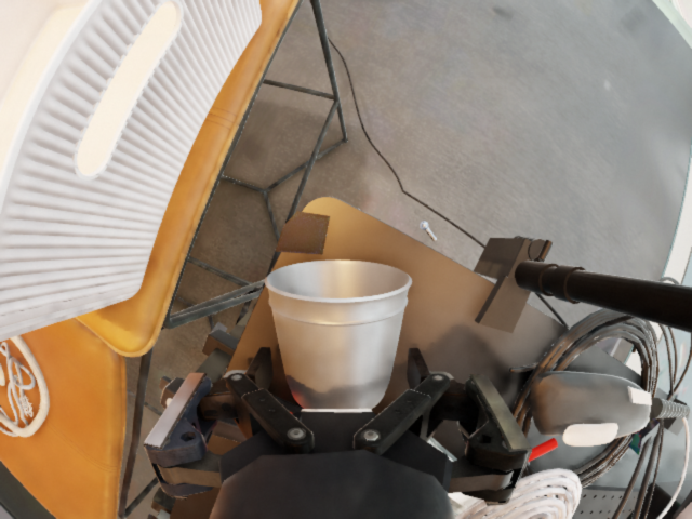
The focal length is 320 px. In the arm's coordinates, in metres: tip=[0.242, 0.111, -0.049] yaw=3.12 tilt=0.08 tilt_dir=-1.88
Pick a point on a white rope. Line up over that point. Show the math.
White rope: at (42, 416)
Where the gripper would land: (339, 351)
Offset right in the image ≈ -0.403 m
Offset up in the image ≈ -0.155 m
Image right, in the arm's axes = (cos(yaw), sin(yaw)) = (cos(3.12), sin(3.12)) = (-1.000, 0.022)
Image up, in the arm's axes = (-sin(yaw), cos(yaw)) = (-0.022, -1.000)
Move = offset right × image right + offset up × image up = -0.403 × (-1.000, 0.022) + (-0.155) × (-0.022, -1.000) = (0.406, 0.146) m
New position = tip + move = (0.242, 0.111) + (0.406, 0.146) = (0.648, 0.257) m
Distance to move = √(0.406² + 0.146²) = 0.431 m
Lined up before the move (within 0.02 m)? 0.431 ≥ 0.02, so no
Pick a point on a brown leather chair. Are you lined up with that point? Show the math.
Brown leather chair: at (187, 213)
Where the gripper would land: (339, 351)
Offset right in the image ≈ -0.129 m
Offset up in the image ≈ 0.096 m
Image right, in the arm's axes = (cos(yaw), sin(yaw)) = (cos(3.12), sin(3.12)) = (-1.000, 0.022)
Image up, in the arm's axes = (-sin(yaw), cos(yaw)) = (-0.022, -1.000)
Move = offset right × image right + offset up × image up = -0.129 × (-1.000, 0.022) + 0.096 × (-0.022, -1.000) = (0.127, -0.099) m
New position = tip + move = (0.242, 0.111) + (0.127, -0.099) = (0.369, 0.012) m
Distance to move = √(0.127² + (-0.099)²) = 0.161 m
Lined up (within 0.02 m)? 0.161 ≥ 0.02, so no
